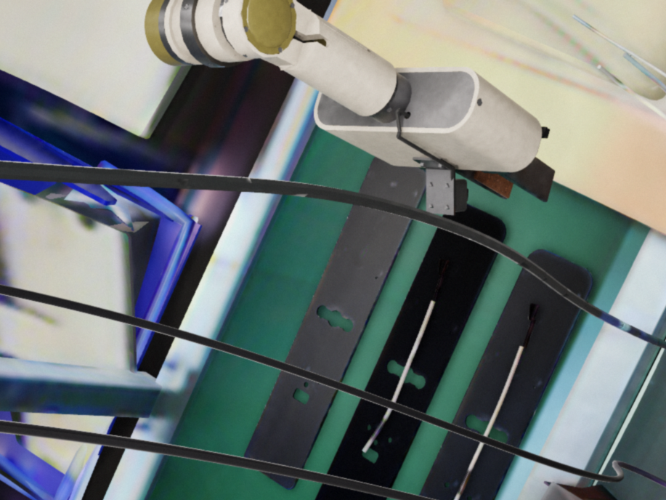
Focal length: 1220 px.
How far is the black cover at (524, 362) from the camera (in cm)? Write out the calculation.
True size ≈ 7.3 cm
Edges: (487, 345), (551, 375)
Apparent size = √((551 − 487)² + (375 − 345)²) = 71 px
Depth = focal length × true size / apparent size = 1220 × 7.3 / 71 = 125.4 cm
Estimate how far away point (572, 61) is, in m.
1.15
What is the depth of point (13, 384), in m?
1.19
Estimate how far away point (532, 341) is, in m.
1.19
